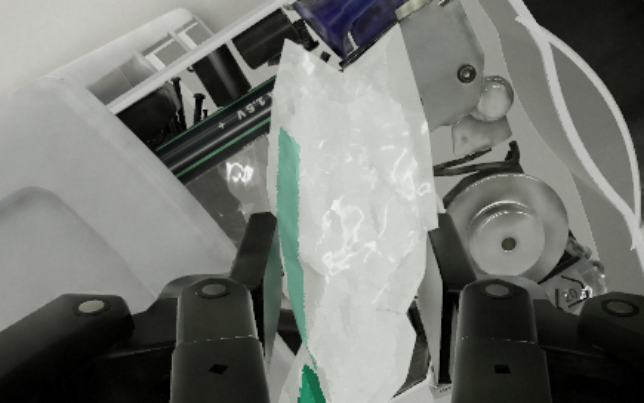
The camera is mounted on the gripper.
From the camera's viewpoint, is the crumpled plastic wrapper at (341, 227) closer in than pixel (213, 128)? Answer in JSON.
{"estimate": true}
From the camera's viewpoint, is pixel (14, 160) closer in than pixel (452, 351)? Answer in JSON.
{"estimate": false}
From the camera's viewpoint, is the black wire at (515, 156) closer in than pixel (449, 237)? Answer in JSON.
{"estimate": false}
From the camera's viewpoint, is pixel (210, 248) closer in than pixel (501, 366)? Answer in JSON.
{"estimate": false}
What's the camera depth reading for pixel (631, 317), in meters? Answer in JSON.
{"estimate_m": 0.108}
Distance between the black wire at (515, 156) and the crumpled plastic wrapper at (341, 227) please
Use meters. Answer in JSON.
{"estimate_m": 0.110}
